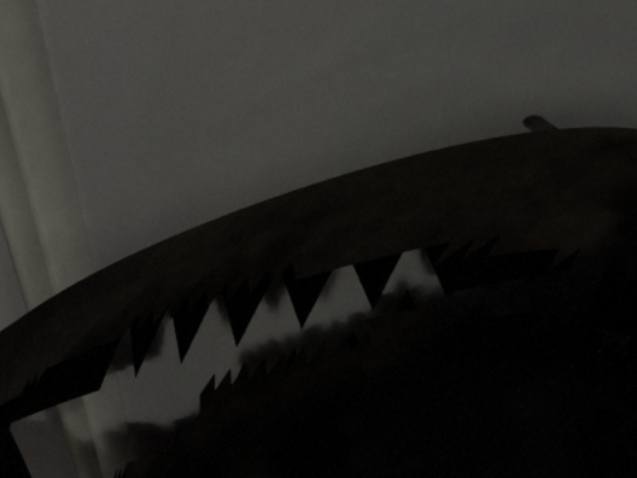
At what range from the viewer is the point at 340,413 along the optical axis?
0.419 feet

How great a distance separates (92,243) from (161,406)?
4.4 centimetres

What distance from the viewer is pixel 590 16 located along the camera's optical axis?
0.430ft

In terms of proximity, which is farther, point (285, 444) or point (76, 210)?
point (76, 210)

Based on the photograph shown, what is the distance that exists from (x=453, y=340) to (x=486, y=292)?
51 mm

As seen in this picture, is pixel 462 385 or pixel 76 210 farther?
pixel 76 210

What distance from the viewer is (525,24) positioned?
132 mm

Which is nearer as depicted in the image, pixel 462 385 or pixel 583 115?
pixel 462 385

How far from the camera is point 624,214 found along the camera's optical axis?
0.391 feet

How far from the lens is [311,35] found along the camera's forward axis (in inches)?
5.32

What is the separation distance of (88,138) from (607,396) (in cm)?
6.4

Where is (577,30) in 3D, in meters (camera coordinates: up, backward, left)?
(0.020, -0.133, -0.025)

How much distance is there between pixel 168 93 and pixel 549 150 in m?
0.04

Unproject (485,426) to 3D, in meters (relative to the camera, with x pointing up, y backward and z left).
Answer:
(-0.016, -0.118, -0.014)

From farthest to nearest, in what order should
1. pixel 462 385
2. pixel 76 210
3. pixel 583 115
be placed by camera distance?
pixel 76 210, pixel 583 115, pixel 462 385

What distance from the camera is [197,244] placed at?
139 millimetres

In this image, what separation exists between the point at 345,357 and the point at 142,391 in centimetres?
7.5

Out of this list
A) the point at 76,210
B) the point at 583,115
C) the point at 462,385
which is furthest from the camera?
the point at 76,210

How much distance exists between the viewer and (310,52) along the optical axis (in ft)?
0.45

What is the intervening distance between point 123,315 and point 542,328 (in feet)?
0.15

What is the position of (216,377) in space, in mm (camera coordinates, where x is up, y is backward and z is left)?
(-20, -196, 15)

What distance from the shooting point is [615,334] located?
0.18 m

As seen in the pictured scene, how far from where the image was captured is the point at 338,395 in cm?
13.0
